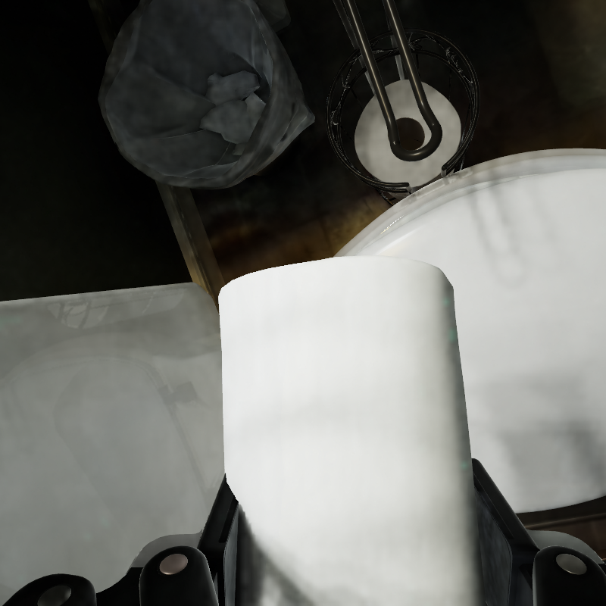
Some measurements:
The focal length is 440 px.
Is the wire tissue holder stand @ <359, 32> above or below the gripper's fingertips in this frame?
Above
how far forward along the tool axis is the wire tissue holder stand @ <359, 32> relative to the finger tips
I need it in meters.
Approximately 0.143 meters
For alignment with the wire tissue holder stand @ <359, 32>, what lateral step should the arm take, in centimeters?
Right by 1.2 centimeters
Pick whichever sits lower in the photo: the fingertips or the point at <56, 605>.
The point at <56, 605>
